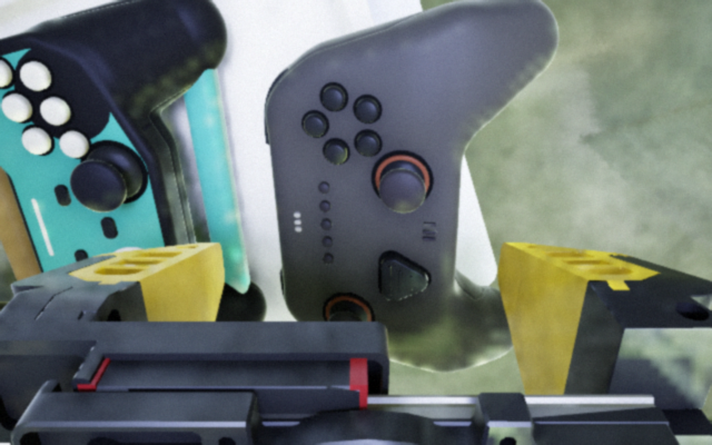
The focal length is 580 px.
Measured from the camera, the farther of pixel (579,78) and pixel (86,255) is pixel (579,78).
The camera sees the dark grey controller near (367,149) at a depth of 196 mm.
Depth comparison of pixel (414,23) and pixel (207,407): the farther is pixel (414,23).
